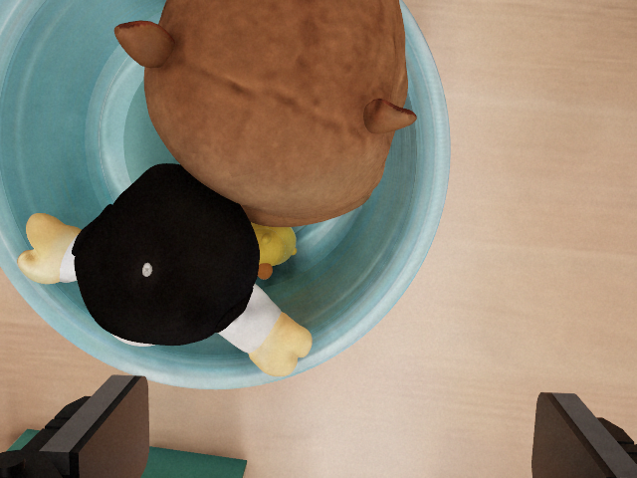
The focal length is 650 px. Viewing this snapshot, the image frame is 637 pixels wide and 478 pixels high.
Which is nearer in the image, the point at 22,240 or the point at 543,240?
the point at 22,240

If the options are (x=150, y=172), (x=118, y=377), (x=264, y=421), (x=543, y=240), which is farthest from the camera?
(x=264, y=421)

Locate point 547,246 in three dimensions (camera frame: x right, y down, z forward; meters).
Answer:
(0.147, 0.005, 0.415)

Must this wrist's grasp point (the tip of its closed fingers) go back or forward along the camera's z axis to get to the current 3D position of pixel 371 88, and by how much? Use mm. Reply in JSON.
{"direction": "forward", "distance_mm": 79}

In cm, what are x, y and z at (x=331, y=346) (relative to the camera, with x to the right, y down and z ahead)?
(0.7, 5.6, 33.8)

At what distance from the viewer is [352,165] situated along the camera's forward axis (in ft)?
0.81

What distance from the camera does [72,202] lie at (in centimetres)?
38.5

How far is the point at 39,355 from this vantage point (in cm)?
44.2

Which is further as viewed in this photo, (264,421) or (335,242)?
(264,421)

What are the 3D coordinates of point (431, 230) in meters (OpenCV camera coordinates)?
(0.057, -0.004, 0.325)

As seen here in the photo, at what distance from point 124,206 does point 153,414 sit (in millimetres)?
250

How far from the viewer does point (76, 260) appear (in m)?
0.25

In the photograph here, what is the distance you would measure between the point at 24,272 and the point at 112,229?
3.92 inches

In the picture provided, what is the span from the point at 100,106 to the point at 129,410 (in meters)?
0.31

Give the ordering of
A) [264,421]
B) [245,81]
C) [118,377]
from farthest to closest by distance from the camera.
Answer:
[264,421] → [245,81] → [118,377]

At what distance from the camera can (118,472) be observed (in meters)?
0.13

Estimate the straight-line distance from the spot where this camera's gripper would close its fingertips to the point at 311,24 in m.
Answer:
0.13

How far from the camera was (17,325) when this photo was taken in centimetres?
43.8

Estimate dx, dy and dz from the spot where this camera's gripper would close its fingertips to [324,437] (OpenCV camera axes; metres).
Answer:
(0.000, 0.097, 0.298)

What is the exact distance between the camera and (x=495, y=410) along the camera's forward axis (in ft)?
1.44

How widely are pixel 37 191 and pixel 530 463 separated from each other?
362 mm

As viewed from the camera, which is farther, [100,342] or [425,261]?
[425,261]

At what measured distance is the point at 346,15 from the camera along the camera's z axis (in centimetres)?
21.5

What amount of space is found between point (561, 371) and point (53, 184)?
342 mm

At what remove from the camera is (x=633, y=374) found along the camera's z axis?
1.409ft

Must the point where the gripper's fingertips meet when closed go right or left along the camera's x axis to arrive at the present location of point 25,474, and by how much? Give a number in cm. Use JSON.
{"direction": "left", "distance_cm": 4.9}

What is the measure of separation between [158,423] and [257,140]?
0.29 metres
